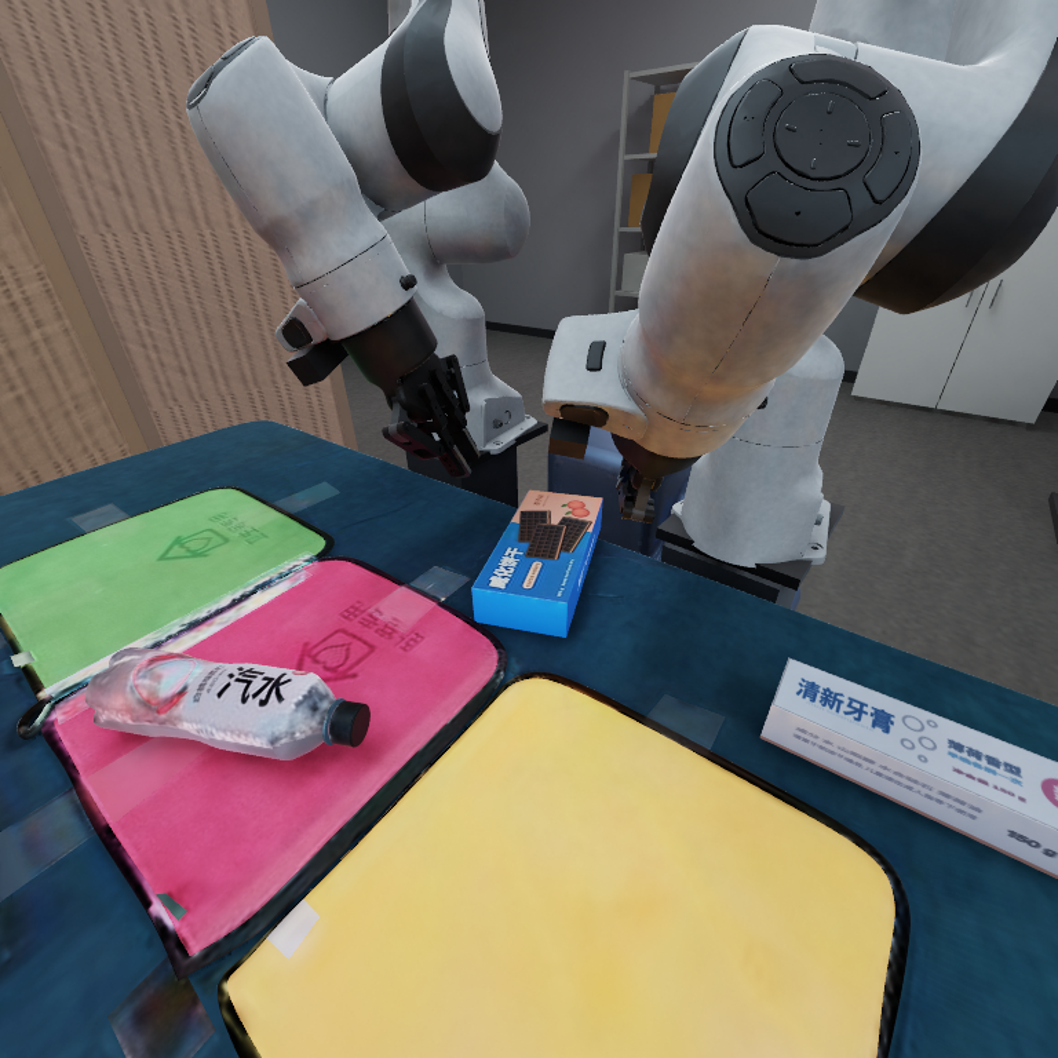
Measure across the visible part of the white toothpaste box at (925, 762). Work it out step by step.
True span ≈ 6.9 cm
Opposite edges: (904, 807), (946, 719)
Span in the image = √((946 − 904)² + (807 − 719)²) = 98 px
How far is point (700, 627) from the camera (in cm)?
51.2
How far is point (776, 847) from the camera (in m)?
0.33
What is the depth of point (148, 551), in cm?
63.4
